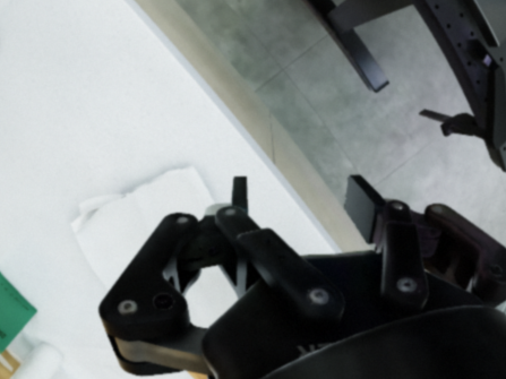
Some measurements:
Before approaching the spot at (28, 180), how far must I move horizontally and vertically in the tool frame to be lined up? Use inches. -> Shift 12.0 inches left and 3.1 inches down.
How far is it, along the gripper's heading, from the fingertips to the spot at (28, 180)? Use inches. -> 6.6 inches ahead.
